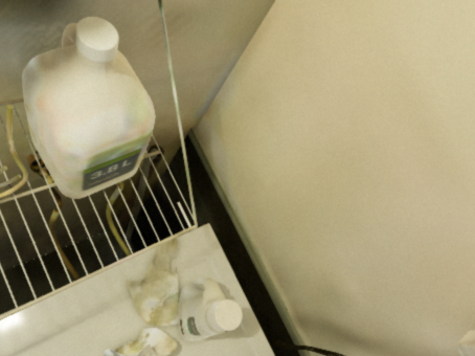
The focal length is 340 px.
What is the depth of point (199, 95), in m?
0.89
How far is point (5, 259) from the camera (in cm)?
144.3
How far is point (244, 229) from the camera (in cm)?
101.7
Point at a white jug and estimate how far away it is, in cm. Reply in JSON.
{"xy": [100, 123], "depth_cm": 40.6}
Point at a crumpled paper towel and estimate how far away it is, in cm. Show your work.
Pixel: (153, 291)
Edge pixels: (126, 283), (177, 281)
Apparent size = √((177 - 126)² + (283 - 281)²) = 51 px
True size ≈ 12.6 cm
Distance = focal length · true size / apparent size = 340 · 12.6 / 51 = 84.0 cm
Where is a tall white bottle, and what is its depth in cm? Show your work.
Pixel: (199, 304)
Edge pixels: (200, 277), (202, 339)
Apparent size = √((202 - 200)² + (339 - 277)²) = 62 px
True size ≈ 13.2 cm
Distance = focal length · true size / apparent size = 340 · 13.2 / 62 = 72.4 cm
